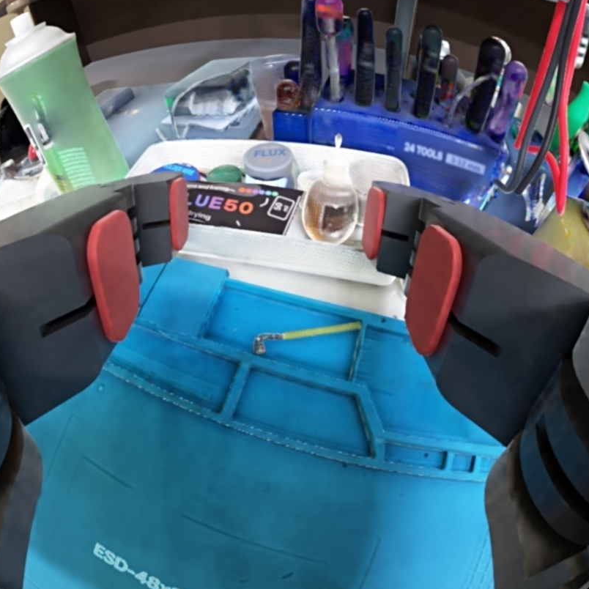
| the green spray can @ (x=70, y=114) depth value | 140 millimeters |
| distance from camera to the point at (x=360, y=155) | 213 millimeters |
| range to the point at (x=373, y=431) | 148 millimeters |
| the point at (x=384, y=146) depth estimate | 205 millimeters |
